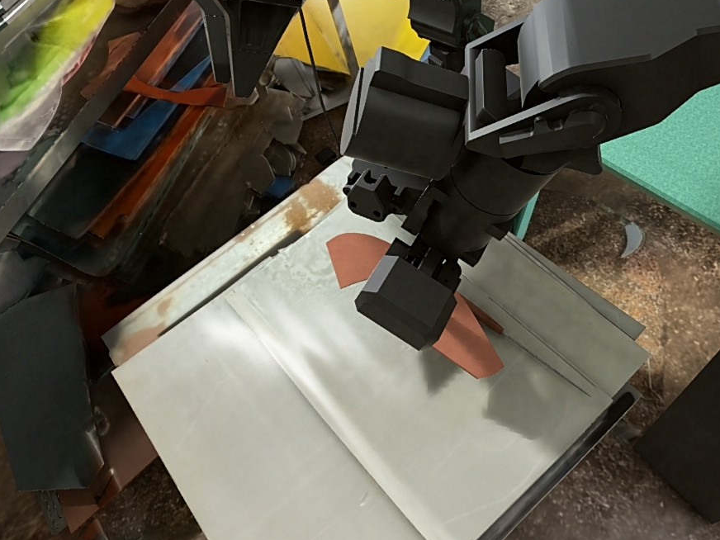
the long orange strip at pixel (127, 206) depth value	93.3 cm.
shallower of the blue board at pixel (161, 111) and the skewed grey plate at pixel (612, 315)	The skewed grey plate.
farther one between the spot at pixel (211, 136) and the spot at pixel (328, 438)	The spot at pixel (211, 136).
